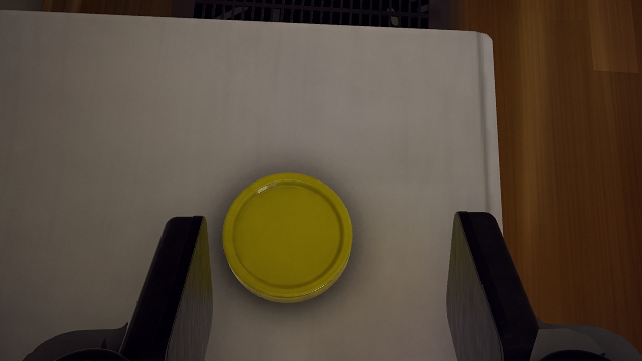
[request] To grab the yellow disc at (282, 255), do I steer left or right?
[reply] left
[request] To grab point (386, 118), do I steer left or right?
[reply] right
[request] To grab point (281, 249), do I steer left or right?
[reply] left
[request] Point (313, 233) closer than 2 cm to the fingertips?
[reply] no
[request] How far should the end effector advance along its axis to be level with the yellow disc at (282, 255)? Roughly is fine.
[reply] 4 cm
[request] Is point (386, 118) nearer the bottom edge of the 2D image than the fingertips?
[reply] no
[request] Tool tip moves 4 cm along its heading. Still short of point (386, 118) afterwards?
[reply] yes
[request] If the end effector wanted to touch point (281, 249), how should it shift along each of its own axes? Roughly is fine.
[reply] left: 1 cm, down: 3 cm, forward: 4 cm
